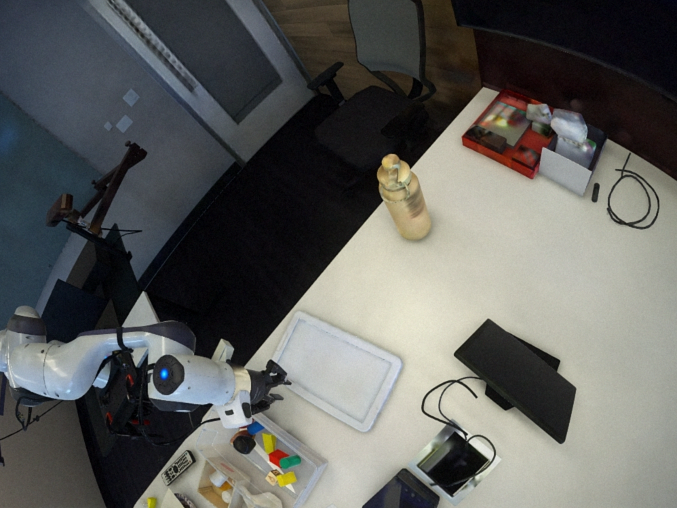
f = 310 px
As the crow flies, the spot at (94,267) to the black tablet display at (539,379) is 1637 mm.
The distance between the lens and the chair at (361,142) is 1390 mm.
Between the tan water bottle at (410,218) and the black tablet display at (539,379), the object deeper in the scene is the tan water bottle.
From the camera's viewpoint, the closer of the spot at (294,162) and the white lid at (343,372) is the white lid at (343,372).
The direct distance between the chair at (361,142) and the white lid at (343,372) works out to 1055 mm.
